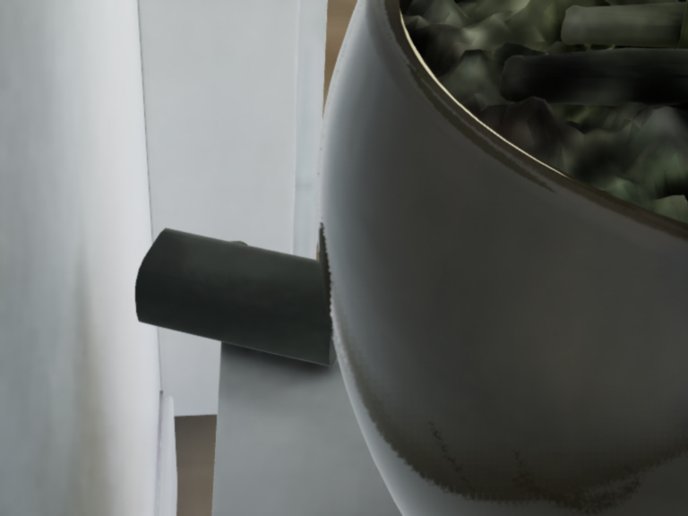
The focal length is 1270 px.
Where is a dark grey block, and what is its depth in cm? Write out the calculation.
Location: (181, 278)
Edge pixels: (230, 343), (253, 246)
Span in pixels = √((253 − 230)² + (343 − 246)²) = 100 px
Actual span ≈ 4.3 cm
Depth = focal length × actual span ÷ span in pixels = 1270 × 4.3 ÷ 100 = 54.6 cm
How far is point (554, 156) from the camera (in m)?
0.311
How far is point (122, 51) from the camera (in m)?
0.787
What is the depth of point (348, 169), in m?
0.311
